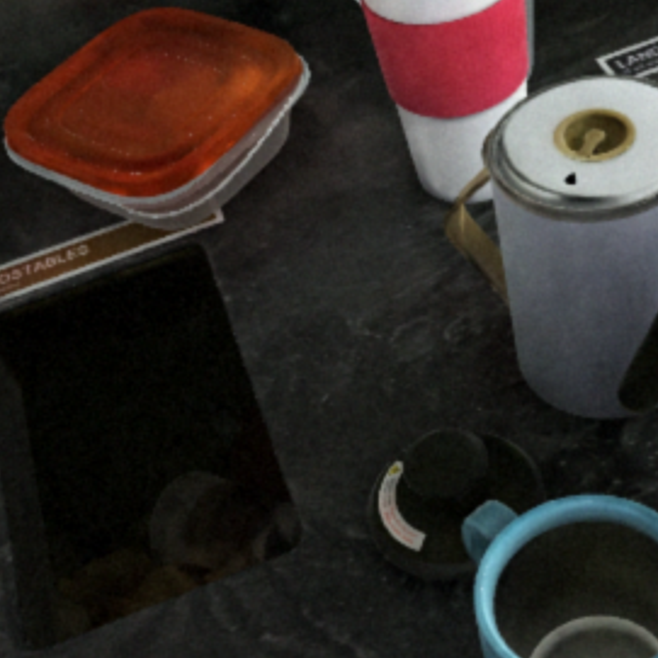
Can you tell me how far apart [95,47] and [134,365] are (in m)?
0.241

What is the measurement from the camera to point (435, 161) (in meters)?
0.669

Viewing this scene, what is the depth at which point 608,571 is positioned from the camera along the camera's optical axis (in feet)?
1.455

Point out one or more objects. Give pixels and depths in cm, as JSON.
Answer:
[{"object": "white cup", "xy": [474, 49], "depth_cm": 60.8}, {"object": "white lidded container", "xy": [576, 263], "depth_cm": 48.2}]

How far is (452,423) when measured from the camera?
1.880 feet

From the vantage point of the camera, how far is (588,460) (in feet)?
1.762

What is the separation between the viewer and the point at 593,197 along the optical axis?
0.464 m

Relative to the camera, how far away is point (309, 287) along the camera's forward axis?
0.667 m

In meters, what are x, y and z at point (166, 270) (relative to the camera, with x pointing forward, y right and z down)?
(0.726, -0.095, -0.032)

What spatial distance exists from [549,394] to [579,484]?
4.9cm

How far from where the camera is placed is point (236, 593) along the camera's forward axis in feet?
1.749

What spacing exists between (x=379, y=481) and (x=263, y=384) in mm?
110

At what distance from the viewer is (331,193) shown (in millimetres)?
721

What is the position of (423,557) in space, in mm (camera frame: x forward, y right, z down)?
(503, 41, 100)
